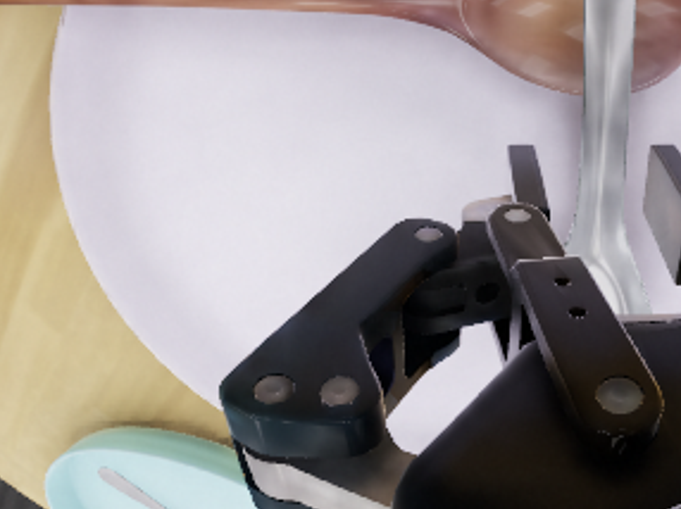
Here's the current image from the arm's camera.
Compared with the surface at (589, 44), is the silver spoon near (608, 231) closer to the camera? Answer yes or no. no
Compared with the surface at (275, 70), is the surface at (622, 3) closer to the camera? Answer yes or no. yes
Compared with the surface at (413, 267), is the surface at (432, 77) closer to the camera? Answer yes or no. no
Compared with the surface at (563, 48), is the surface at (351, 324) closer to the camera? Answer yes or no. yes
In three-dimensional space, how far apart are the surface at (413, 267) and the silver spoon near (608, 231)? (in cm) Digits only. 10.1
